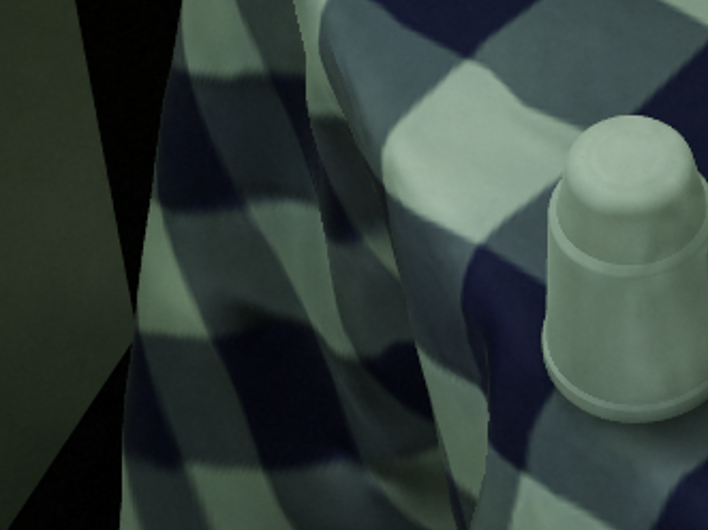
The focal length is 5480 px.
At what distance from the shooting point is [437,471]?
1506 millimetres

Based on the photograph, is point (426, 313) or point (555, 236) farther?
point (426, 313)

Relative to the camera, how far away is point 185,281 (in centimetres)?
152.7

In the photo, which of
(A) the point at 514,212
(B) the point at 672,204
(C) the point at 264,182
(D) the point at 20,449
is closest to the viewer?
(B) the point at 672,204

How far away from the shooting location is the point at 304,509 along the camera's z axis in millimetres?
1544

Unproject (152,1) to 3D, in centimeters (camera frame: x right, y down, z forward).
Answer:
(-6.9, -9.1, 189.5)

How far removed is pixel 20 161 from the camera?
2296 millimetres

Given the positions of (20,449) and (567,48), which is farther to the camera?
(20,449)

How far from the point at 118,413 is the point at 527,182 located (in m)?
0.789

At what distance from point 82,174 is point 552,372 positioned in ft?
3.390

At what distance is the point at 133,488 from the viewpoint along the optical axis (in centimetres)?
161.2

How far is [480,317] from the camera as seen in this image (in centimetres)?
129.4

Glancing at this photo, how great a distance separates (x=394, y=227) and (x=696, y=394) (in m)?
0.103

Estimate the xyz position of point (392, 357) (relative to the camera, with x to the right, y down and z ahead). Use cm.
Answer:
(1.0, 2.5, 146.1)

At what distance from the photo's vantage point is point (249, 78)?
1.445 m

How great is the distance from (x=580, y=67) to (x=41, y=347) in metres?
0.923

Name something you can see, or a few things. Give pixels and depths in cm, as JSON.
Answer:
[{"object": "white plastic bottle", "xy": [655, 255], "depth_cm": 122.6}]

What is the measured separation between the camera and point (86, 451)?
81.76 inches
